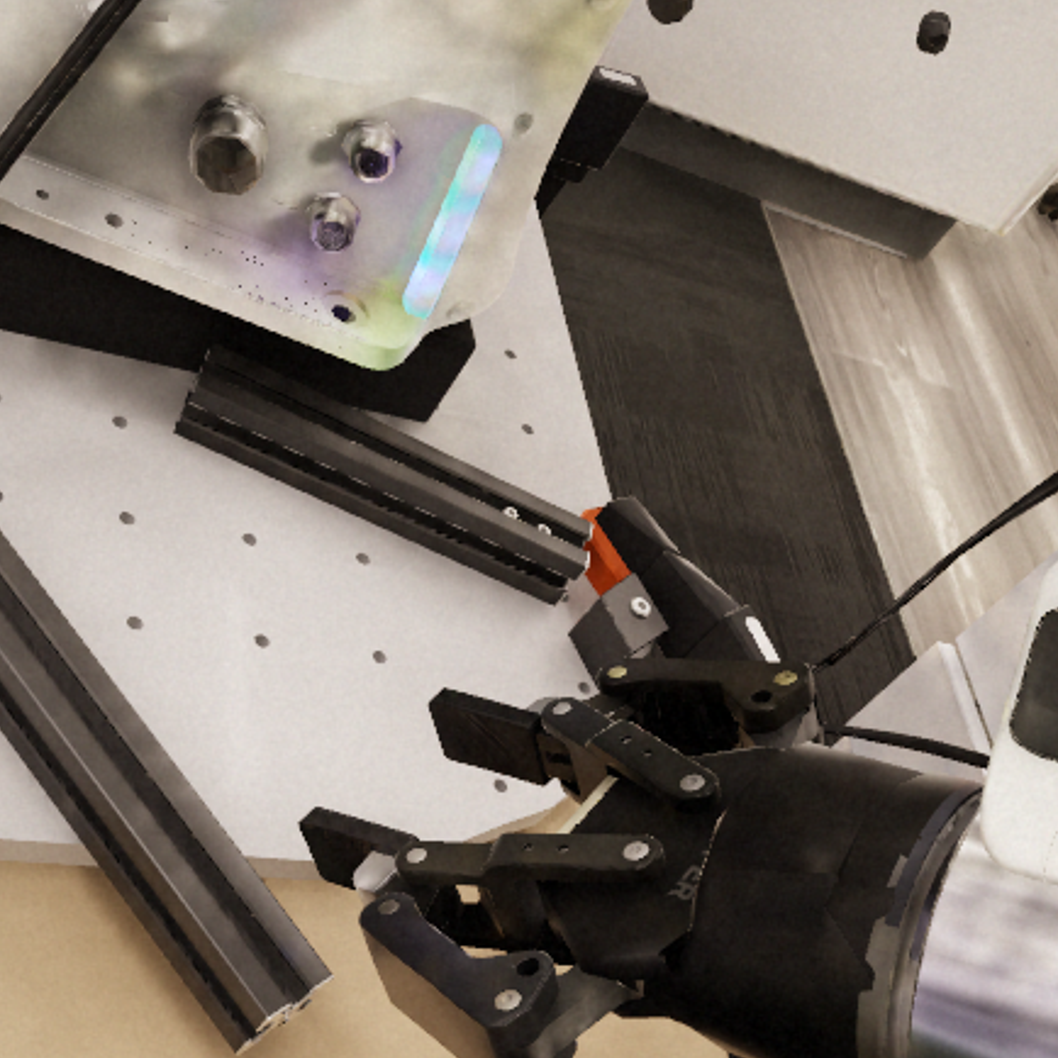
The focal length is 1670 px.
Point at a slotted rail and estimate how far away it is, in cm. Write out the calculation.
Location: (118, 822)
Opposite edges: (10, 745), (107, 673)
Size in pixels = √((107 − 10)² + (745 − 673)²) = 121 px
Physical size ≈ 3.4 cm
Depth = focal length × physical size ÷ size in pixels = 1670 × 3.4 ÷ 121 = 46.9 cm
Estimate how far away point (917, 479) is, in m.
2.300
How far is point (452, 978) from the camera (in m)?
0.370
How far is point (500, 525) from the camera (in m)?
0.591
